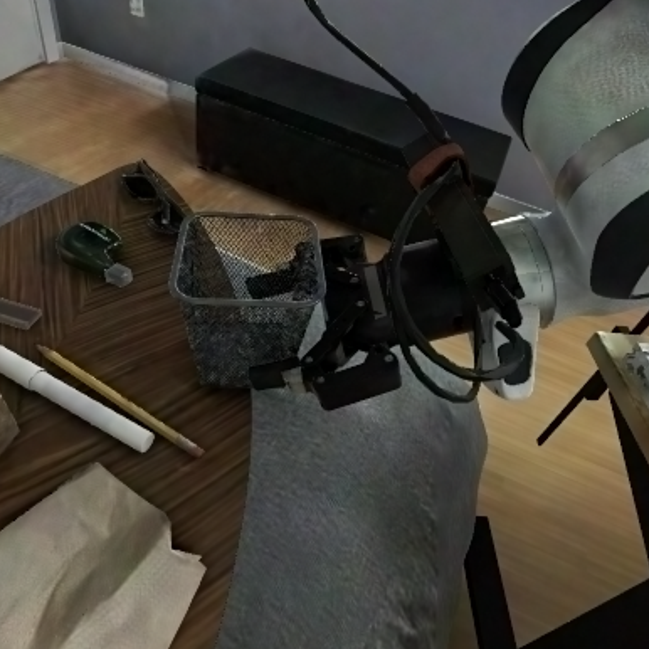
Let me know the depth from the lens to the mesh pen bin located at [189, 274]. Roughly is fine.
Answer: roughly 37 cm
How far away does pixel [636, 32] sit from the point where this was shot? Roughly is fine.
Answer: roughly 29 cm
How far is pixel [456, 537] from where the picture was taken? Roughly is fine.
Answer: roughly 98 cm
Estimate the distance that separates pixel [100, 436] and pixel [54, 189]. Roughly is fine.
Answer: roughly 115 cm
